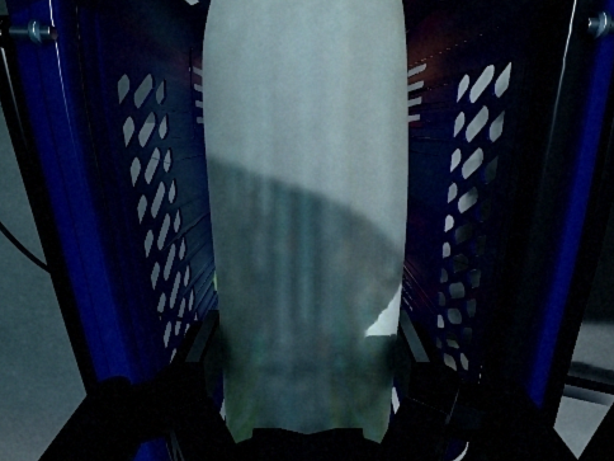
1. How far back is pixel <524, 305> relative to pixel <274, 424>, as seen by the camera? Use a full sentence.
In this image, pixel <524, 305> is behind pixel <274, 424> by roughly 3.8 inches.
2. What's the distance to the blue basket at <541, 277> from the camera position? Use a full sentence.
The camera's distance to the blue basket at <541, 277> comes out to 9.1 inches.
3. Depth to pixel <331, 316>, please. Use a full sentence.
From the look of it, pixel <331, 316> is 4.8 inches from the camera.
4. Find the depth of pixel <6, 293>. Use a full sentence.
From where the picture was taken, pixel <6, 293> is about 24.7 inches away.
